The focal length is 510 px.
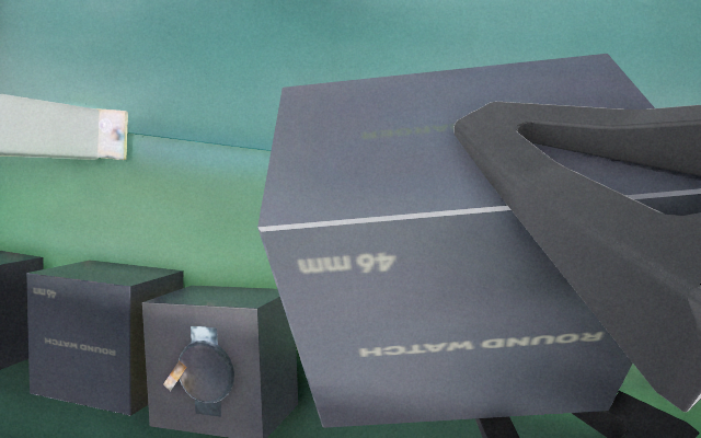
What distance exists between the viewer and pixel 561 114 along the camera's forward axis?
0.373 ft

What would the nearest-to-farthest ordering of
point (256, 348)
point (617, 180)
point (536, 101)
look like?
point (617, 180)
point (536, 101)
point (256, 348)

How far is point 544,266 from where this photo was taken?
116mm

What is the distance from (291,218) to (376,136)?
3.4 cm

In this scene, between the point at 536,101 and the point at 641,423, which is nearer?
the point at 536,101

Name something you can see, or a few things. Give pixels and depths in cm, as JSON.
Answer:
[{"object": "white post", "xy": [103, 136], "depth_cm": 41.1}]

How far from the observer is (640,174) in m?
0.106

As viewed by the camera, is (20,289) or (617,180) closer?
(617,180)

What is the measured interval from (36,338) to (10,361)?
0.264 ft

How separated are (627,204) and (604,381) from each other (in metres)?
0.095

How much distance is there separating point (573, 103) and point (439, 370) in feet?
0.267

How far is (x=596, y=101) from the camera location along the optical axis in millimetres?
128

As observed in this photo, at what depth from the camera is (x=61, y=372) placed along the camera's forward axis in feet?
1.237

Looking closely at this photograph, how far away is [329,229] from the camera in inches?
4.20

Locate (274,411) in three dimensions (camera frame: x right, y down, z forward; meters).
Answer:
(-0.053, 0.133, 0.349)

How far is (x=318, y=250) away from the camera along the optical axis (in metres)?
0.111

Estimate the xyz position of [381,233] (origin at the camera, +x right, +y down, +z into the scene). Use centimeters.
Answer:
(0.7, 0.3, 10.8)

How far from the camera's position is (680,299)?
0.060 metres
